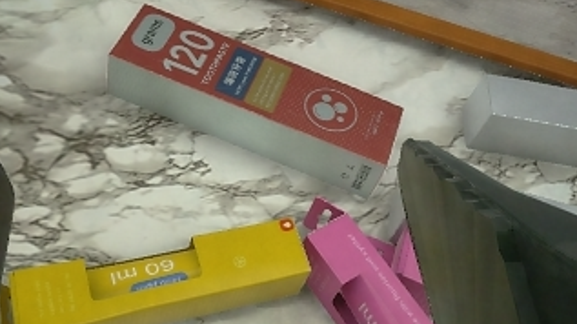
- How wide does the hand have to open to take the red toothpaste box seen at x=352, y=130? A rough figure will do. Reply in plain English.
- About 7 centimetres across.
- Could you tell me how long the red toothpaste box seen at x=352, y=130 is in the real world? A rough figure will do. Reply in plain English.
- Roughly 19 centimetres.
